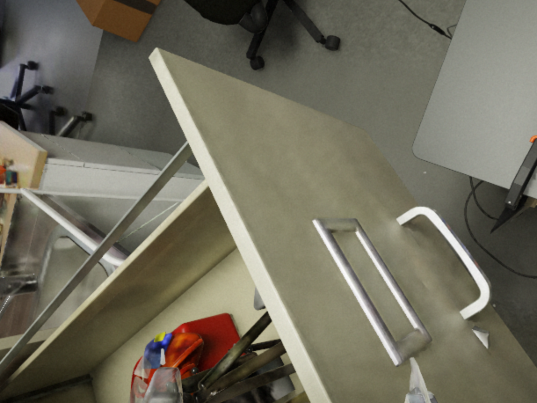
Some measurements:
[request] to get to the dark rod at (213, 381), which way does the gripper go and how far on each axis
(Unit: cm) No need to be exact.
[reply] 5 to the left / 14 down / 18 forward
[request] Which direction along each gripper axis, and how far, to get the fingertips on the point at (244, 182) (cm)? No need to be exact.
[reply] 2 to the left / 4 up / 11 forward
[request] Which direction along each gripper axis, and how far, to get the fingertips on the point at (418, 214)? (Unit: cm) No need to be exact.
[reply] 12 to the right / 2 down / 23 forward
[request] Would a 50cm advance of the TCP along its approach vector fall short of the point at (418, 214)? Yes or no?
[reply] no
